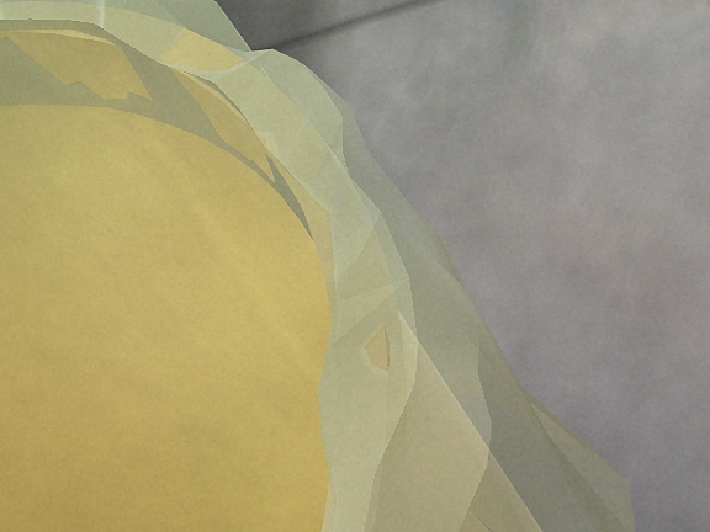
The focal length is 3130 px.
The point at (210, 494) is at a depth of 22.9 inches.
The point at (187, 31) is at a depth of 18.6 inches.
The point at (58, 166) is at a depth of 20.4 inches.
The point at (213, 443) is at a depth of 22.4 inches.
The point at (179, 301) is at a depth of 21.1 inches.
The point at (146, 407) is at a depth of 22.3 inches.
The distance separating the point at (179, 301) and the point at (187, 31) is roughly 3.0 inches.
